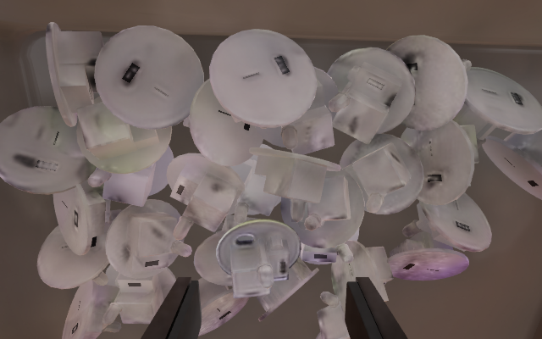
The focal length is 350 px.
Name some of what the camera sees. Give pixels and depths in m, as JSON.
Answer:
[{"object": "whitish plastic disc", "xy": [152, 239], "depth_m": 0.133}]

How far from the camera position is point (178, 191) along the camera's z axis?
132mm

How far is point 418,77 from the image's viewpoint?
0.12m

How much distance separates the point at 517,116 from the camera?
117 mm

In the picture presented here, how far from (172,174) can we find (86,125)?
36mm

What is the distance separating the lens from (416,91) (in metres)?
0.12

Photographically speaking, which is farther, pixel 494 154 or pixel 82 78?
pixel 494 154

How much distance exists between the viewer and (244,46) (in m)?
0.11

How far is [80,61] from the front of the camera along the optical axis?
0.11m

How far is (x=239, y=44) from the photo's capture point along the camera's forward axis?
107 millimetres

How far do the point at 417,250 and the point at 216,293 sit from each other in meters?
0.09

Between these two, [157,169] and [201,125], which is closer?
[201,125]

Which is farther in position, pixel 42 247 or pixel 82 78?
pixel 42 247

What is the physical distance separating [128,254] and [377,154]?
0.10 m

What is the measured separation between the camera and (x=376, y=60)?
0.12 meters

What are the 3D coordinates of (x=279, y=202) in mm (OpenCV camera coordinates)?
(4, 14, 150)

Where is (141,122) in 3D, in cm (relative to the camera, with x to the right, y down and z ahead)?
(-4.4, -1.6, 11.7)

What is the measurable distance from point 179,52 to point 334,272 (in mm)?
115
